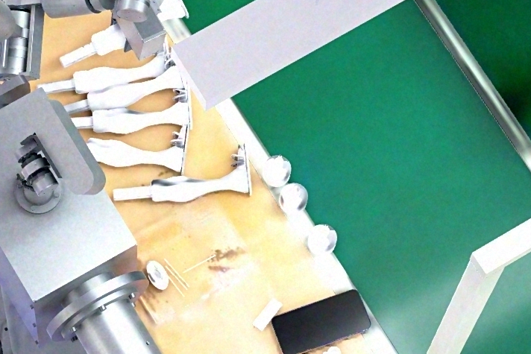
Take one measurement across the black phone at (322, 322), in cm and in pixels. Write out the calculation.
Physical size: about 15.8 cm
Opposite edges: (276, 338), (365, 308)
Size in pixels = sqrt((365 - 276)^2 + (338 - 308)^2) = 94 px
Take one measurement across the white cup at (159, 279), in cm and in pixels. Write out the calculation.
Physical size: about 5.2 cm
Opposite edges: (150, 261), (164, 289)
Size in pixels = sqrt((164 - 150)^2 + (289 - 261)^2) = 31 px
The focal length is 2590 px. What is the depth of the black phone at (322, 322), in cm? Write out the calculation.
Distance from the camera = focal length * physical size / size in pixels = 2590 * 15.8 / 94 = 435.3 cm
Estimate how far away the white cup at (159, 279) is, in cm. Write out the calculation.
Distance from the camera = focal length * physical size / size in pixels = 2590 * 5.2 / 31 = 434.5 cm
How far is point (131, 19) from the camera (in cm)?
413.9
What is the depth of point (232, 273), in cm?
434.9
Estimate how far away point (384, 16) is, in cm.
452.3
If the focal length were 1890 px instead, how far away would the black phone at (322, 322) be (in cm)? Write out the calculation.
Distance from the camera = focal length * physical size / size in pixels = 1890 * 15.8 / 94 = 317.7 cm
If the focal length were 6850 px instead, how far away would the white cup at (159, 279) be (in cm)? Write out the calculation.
Distance from the camera = focal length * physical size / size in pixels = 6850 * 5.2 / 31 = 1149.0 cm
